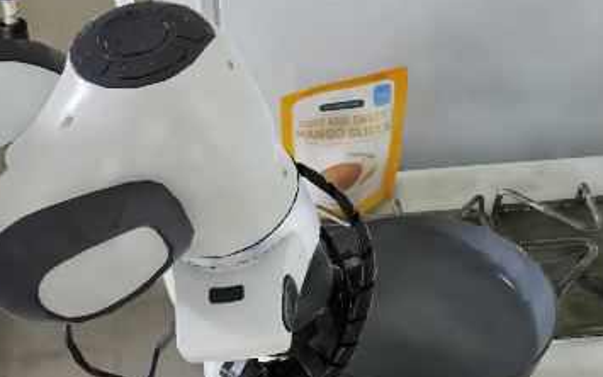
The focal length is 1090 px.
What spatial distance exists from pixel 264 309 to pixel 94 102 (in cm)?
15.3

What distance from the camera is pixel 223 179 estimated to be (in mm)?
563

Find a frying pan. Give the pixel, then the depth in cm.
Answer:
(444, 357), 83.4 cm

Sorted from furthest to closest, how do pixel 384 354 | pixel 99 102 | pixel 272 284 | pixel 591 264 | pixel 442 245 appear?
pixel 591 264
pixel 442 245
pixel 384 354
pixel 272 284
pixel 99 102

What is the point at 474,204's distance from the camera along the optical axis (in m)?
1.248

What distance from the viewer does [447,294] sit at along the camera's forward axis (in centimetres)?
89.2

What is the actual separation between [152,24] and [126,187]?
0.267 feet

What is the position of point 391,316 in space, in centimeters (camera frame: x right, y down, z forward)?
(7.3, 10.3, 87.1)

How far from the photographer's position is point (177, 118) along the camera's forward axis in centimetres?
52.9

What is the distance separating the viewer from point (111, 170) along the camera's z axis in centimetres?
53.8

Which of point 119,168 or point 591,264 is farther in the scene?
point 591,264

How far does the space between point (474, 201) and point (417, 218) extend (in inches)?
14.00

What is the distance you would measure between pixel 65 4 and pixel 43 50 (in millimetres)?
1885

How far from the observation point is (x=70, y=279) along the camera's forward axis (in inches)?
21.50

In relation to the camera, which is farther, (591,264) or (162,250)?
(591,264)

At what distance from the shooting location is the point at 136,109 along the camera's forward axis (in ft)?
1.708

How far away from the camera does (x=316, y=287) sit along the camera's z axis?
0.673 metres

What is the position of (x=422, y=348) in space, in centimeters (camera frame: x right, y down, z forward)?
(9.4, 12.5, 84.2)
